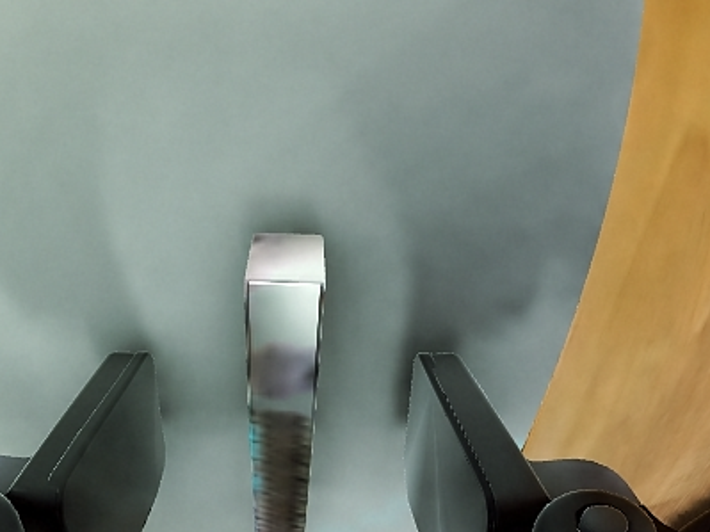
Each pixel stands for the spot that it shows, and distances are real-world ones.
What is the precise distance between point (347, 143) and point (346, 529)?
88 millimetres

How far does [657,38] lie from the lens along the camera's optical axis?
120 mm

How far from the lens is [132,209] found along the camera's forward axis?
0.062 meters

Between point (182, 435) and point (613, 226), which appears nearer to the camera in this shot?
point (182, 435)

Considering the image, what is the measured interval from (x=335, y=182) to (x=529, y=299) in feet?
0.115

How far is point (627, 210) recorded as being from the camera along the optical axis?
0.491 feet

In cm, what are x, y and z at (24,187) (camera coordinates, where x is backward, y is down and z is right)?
(-5.8, -1.1, -4.3)

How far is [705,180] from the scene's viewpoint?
0.146m

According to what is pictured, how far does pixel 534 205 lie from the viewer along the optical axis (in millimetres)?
67

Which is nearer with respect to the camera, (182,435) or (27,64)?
(27,64)

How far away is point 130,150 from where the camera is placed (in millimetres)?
58

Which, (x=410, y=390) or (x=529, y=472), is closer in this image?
(x=529, y=472)

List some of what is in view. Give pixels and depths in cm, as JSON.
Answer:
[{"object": "bar", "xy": [294, 283], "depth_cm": 5.7}]

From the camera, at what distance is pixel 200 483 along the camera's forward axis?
9.5cm

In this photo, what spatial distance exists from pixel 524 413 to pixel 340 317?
42 millimetres

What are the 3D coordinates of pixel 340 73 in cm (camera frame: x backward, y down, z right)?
(-5.6, -2.2, -0.1)

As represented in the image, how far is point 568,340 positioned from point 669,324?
0.047m

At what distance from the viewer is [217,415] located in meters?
0.084
